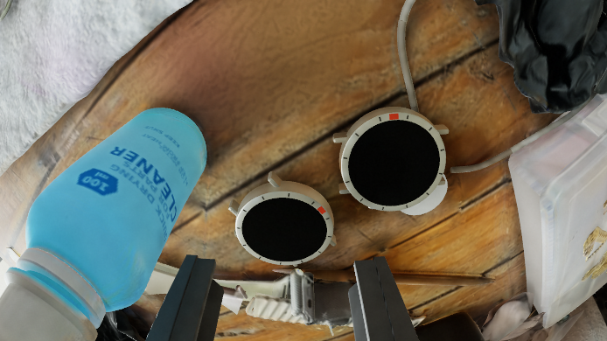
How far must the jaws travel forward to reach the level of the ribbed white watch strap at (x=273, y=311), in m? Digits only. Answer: 0.025
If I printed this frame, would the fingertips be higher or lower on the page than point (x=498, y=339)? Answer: higher
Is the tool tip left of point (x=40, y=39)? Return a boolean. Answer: false
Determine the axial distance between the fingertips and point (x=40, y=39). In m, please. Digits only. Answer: 0.018
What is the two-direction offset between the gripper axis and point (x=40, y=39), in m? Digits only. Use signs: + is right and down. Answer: -0.105, -0.103
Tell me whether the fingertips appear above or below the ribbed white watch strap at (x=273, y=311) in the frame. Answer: above
